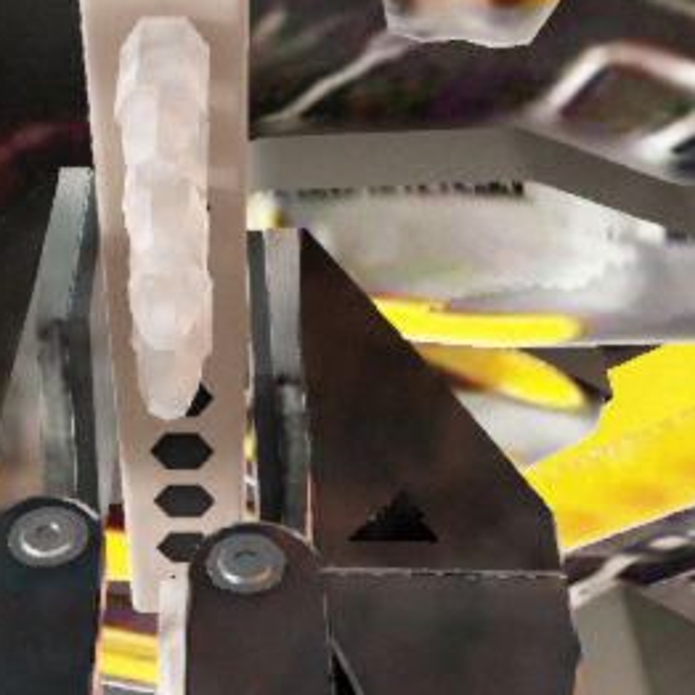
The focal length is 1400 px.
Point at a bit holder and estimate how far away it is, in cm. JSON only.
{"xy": [141, 27], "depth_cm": 9.9}
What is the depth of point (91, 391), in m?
0.110
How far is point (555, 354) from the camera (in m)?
0.221
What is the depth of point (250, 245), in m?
0.119
